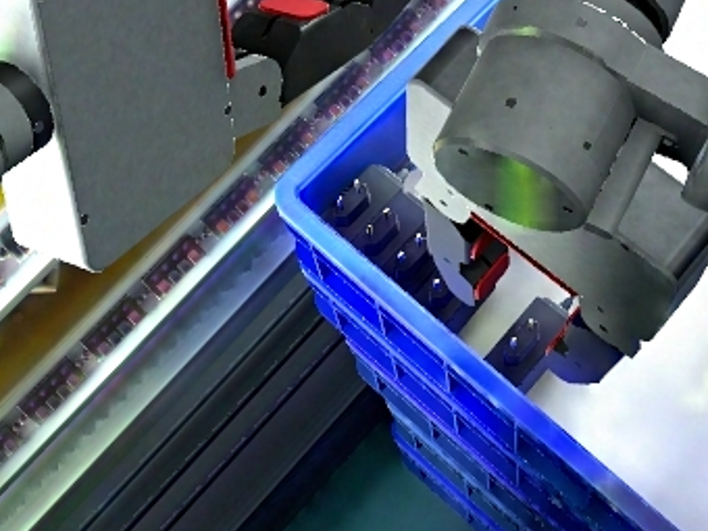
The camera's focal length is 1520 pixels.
Tell me how far into the scene the surface at x=346, y=155 sits, measured from the camera. (in cm) 113.9
Along the viewing direction, how far away is the surface at x=180, y=427? (in cm) 144.0
I'd like the distance from the camera to the surface at x=153, y=359. (in cm) 141.5
Find the real distance, not the image one, between the surface at x=67, y=61 and the surface at x=298, y=427. (in cm) 83.0
dist the surface at x=380, y=11 to the surface at x=180, y=427? (in cm) 68.0
Does the surface at x=67, y=61 lie farther from the camera than the surface at x=298, y=427? Return a boolean. false
If you measured straight from the surface at x=153, y=359 to the surface at x=346, y=155 with a ruler, what would you get? (in cm) 37.0
Give me the depth of the surface at x=296, y=82. (in cm) 79.8
